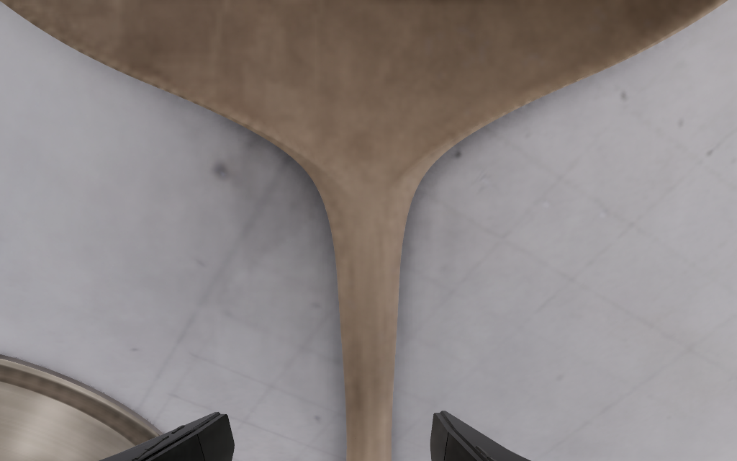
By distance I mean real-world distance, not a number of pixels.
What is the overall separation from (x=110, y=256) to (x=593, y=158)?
116mm

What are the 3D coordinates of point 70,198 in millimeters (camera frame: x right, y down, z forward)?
(-68, -7, 114)

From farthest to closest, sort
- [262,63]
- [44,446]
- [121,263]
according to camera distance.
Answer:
[44,446], [121,263], [262,63]

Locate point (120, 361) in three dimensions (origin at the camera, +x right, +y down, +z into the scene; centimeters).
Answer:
(-7.1, 3.7, 14.2)

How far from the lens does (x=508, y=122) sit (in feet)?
0.343

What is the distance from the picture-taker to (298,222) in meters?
0.117

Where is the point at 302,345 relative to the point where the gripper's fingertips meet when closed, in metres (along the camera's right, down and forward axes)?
(-0.010, -0.005, 0.034)

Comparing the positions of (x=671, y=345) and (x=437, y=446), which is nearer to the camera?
(x=437, y=446)

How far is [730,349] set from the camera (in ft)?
0.463

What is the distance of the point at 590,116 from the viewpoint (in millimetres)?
104

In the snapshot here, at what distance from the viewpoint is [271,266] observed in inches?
4.89

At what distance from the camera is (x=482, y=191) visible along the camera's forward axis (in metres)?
0.113

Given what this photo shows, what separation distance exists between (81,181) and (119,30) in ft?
0.171

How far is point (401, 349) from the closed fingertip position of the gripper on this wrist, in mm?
39

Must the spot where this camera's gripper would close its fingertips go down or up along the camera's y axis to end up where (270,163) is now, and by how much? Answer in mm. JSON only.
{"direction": "up", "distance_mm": 52}

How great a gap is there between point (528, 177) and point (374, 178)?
0.120ft

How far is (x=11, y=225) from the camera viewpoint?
11.7 cm

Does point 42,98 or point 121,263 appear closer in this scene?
point 42,98

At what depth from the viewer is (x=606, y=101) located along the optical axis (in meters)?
0.102

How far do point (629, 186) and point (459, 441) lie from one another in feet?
0.232

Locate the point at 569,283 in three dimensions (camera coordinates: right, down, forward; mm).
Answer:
(52, 14, 128)

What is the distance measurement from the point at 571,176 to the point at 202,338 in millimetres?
104

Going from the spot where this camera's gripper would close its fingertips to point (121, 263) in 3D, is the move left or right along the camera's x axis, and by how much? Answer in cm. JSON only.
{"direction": "left", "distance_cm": 5.3}

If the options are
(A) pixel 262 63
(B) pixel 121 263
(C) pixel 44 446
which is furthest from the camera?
(C) pixel 44 446

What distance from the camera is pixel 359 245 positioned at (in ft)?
0.345

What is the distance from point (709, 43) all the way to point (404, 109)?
60 millimetres

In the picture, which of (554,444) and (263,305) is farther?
(554,444)
